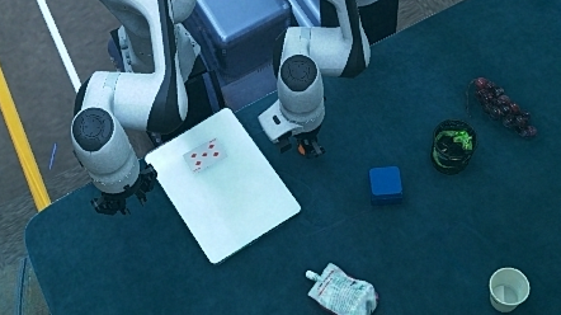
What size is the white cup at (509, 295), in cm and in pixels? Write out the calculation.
Physical size ≈ 8.1 cm
Edge pixels: (509, 268), (509, 311)
Apparent size = 311 - 268 = 43 px
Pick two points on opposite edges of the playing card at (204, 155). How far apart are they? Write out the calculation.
Physical size ≈ 8.7 cm
Edge pixels: (187, 164), (222, 146)
Apparent size = √((222 - 187)² + (164 - 146)²) = 39 px
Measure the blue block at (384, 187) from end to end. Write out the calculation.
Physical size ≈ 8.0 cm
Edge pixels: (383, 167), (386, 205)
Apparent size = √((386 - 383)² + (205 - 167)²) = 38 px
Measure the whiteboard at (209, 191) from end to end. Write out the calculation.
Physical size ≈ 23.2 cm
Edge pixels: (176, 213), (266, 156)
Apparent size = √((266 - 176)² + (213 - 156)²) = 107 px
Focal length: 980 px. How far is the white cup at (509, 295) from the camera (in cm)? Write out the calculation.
Distance = focal length × physical size / apparent size = 980 × 8.1 / 43 = 184.6 cm
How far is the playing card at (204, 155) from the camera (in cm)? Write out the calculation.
Distance = focal length × physical size / apparent size = 980 × 8.7 / 39 = 218.6 cm
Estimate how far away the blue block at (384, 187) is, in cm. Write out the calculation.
Distance = focal length × physical size / apparent size = 980 × 8.0 / 38 = 206.3 cm
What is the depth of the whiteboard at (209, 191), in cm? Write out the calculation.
Distance = focal length × physical size / apparent size = 980 × 23.2 / 107 = 212.5 cm
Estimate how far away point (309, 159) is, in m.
2.119
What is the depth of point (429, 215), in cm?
201.4
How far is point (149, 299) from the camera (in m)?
2.033
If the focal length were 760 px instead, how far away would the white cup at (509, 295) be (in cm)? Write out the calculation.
Distance = focal length × physical size / apparent size = 760 × 8.1 / 43 = 143.2 cm
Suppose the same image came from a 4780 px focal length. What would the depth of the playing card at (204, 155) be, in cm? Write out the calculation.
Distance = focal length × physical size / apparent size = 4780 × 8.7 / 39 = 1066.3 cm
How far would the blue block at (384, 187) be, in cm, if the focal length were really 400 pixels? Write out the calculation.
Distance = focal length × physical size / apparent size = 400 × 8.0 / 38 = 84.2 cm
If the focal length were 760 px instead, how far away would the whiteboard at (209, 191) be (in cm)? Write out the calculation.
Distance = focal length × physical size / apparent size = 760 × 23.2 / 107 = 164.8 cm
